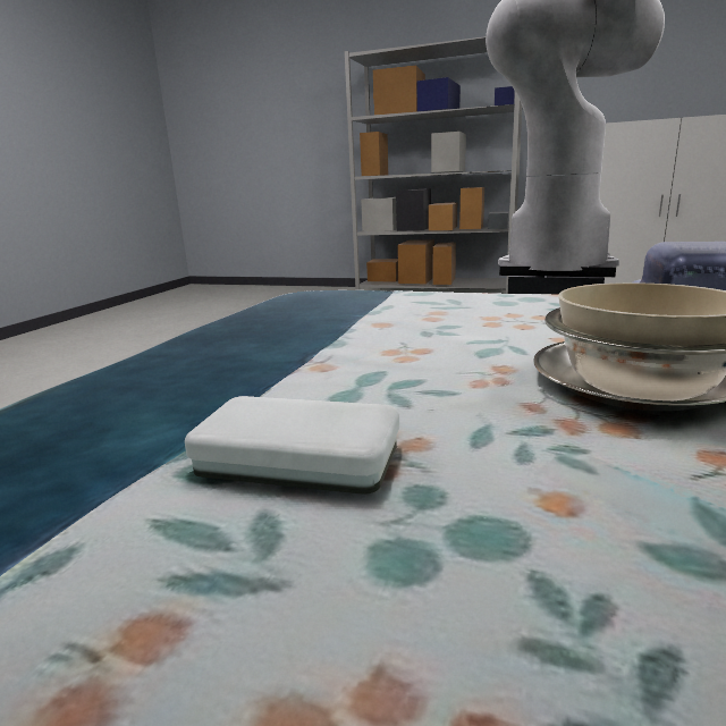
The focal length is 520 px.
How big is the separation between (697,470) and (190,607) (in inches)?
9.66

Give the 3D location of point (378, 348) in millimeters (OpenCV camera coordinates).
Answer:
(14, -13, 480)

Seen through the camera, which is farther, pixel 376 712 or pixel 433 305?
pixel 433 305

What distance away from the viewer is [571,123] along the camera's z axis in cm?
74.4

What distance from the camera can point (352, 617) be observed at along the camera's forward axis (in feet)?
0.596

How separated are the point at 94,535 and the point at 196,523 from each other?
0.144ft

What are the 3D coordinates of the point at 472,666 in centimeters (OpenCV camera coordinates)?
(3.4, 9.4, 16.1)

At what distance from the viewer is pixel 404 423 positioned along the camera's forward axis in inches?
12.97

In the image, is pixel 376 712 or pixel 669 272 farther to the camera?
pixel 669 272

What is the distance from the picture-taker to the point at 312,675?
0.160m

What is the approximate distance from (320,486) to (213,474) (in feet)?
0.194

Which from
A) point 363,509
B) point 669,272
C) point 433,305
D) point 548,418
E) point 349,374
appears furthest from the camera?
point 669,272

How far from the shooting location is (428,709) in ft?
0.487

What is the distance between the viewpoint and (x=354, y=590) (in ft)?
0.637

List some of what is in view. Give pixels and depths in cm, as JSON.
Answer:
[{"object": "beige bowl", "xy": [684, 322], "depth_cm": 29.5}, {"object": "white rectangular board eraser", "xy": [246, 441], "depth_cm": 26.3}]

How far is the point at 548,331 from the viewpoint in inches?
20.06

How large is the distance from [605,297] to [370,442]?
9.91 inches

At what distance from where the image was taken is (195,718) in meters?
0.148
